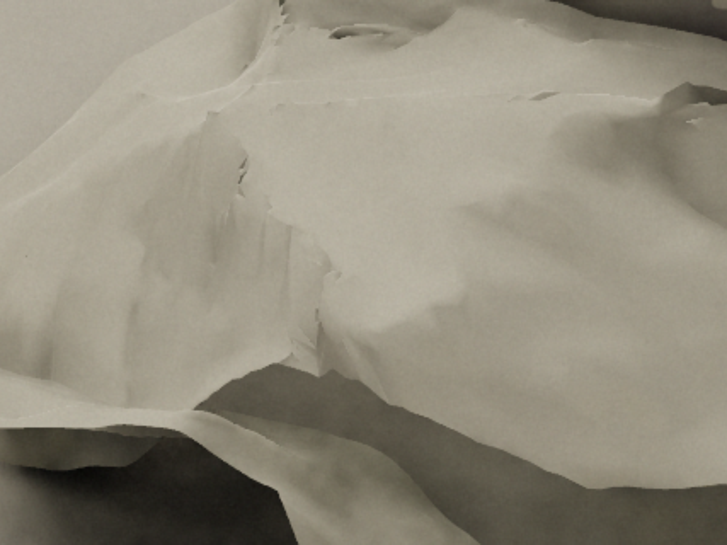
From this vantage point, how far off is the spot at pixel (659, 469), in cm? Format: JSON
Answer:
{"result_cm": 30.4}
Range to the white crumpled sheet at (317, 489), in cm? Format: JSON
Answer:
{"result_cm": 32.8}
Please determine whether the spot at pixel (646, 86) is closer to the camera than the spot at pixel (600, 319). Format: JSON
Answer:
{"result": false}
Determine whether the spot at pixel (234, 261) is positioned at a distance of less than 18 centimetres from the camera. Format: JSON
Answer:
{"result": false}
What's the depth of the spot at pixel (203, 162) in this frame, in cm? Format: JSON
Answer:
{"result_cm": 35.3}
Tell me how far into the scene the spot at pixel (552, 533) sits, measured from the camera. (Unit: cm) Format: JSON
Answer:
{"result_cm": 35.5}
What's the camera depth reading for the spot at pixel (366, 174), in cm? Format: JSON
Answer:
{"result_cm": 33.1}
